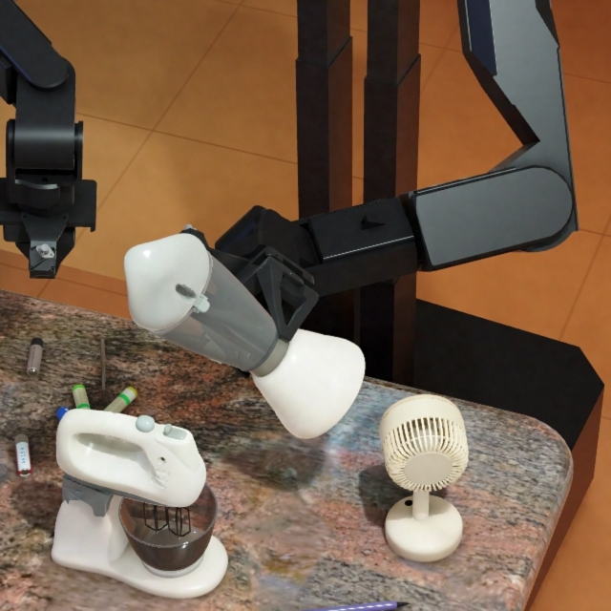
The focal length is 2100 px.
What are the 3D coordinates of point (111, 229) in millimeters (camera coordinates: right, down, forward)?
(-354, -138, 3822)

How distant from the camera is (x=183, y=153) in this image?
3.982m

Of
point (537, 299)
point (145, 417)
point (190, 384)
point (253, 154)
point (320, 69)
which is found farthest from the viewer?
point (253, 154)

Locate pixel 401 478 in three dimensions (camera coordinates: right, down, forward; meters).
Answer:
(0.094, 0.169, 2.048)

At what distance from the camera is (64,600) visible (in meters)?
2.078

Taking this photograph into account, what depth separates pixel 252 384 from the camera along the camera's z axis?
229.6cm

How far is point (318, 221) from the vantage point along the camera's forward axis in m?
2.214

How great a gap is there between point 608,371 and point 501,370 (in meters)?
0.415

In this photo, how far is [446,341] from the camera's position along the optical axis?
323.1 centimetres

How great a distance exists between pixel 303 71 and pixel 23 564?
81.3 centimetres

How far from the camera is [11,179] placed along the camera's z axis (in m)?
2.061

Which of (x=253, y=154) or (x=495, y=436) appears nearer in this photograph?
(x=495, y=436)

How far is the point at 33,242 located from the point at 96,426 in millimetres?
207

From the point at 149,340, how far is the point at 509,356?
38.78 inches

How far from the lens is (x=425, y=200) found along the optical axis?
2.169m

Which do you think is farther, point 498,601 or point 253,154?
point 253,154

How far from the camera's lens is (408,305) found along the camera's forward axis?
9.503ft
